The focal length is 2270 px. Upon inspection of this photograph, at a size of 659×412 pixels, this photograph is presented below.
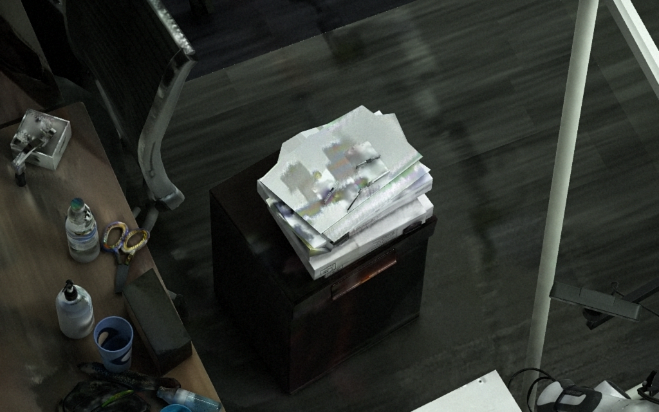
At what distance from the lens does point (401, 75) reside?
5804mm

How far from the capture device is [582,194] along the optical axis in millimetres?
5653

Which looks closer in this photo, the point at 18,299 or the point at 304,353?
the point at 18,299

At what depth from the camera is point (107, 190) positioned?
4.752 meters

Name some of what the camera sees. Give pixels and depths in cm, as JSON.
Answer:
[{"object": "paper sheets", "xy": [352, 175], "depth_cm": 487.5}, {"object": "blue cup", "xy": [120, 345], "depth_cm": 455.4}, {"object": "flat carton", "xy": [367, 237], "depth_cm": 487.8}, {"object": "water bottle", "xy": [83, 248], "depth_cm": 461.5}, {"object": "black box", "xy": [156, 307], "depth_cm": 454.3}, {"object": "scissors", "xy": [121, 271], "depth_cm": 465.5}]

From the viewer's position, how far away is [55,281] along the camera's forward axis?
4.649 m

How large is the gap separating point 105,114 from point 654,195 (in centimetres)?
141.9

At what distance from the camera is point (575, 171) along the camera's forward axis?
18.647ft

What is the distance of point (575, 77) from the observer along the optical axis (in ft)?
13.024

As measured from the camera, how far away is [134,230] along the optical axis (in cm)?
469.8

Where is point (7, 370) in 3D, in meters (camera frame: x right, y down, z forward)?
(-0.647, 0.330, 4.553)

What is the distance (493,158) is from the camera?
18.688ft

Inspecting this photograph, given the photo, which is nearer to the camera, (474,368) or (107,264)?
(107,264)

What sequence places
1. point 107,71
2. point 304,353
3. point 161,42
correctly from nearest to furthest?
point 161,42 → point 107,71 → point 304,353

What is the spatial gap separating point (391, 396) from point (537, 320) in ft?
2.451

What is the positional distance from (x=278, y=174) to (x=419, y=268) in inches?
20.85

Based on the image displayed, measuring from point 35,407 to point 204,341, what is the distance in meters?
0.968

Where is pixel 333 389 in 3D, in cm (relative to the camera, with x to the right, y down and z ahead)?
(0.8, 43.7, 538.7)
